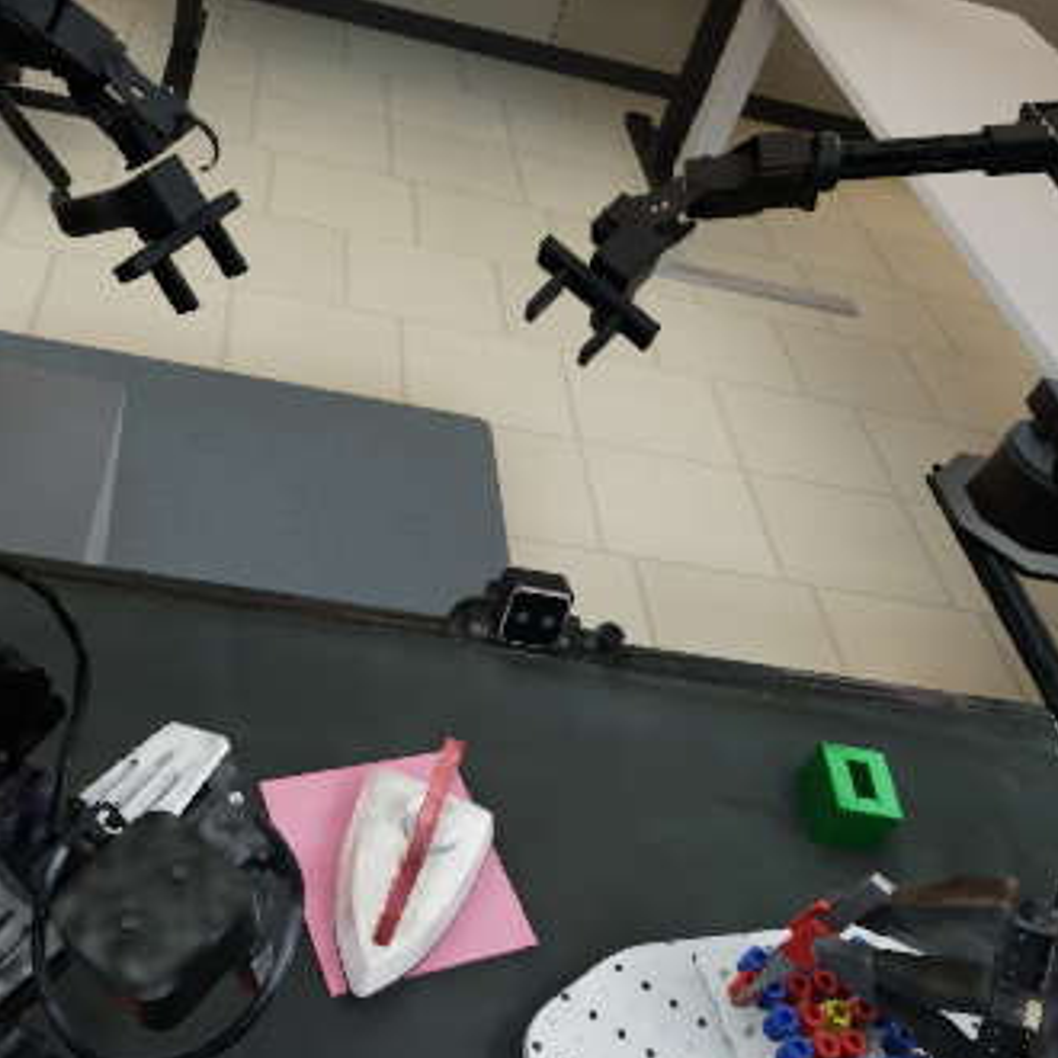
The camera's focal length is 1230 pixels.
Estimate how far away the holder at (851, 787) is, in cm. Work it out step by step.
True size ≈ 6.5 cm
Opposite edges: (836, 743), (861, 849)
Size in pixels = √((861 - 836)² + (849 - 743)²) = 109 px
Distance = focal length · true size / size in pixels = 1230 · 6.5 / 109 = 73.3 cm
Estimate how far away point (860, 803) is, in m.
0.751
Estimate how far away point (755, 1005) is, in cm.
63.5
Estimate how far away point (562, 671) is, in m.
0.825
